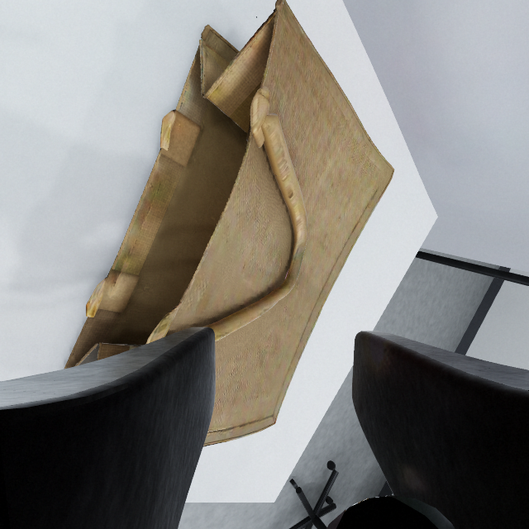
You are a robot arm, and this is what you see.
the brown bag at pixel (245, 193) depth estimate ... 8.7 in.
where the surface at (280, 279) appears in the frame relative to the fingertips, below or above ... Above.
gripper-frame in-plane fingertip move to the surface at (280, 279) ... Right: 0.5 in / down: 0.7 in.
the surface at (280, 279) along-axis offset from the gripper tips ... 9.8 in.
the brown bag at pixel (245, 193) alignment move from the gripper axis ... Left: 0.8 in / up: 2.5 in.
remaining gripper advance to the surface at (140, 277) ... 8.7 in.
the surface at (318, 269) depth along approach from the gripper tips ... 12.2 in.
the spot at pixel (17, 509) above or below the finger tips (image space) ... Below.
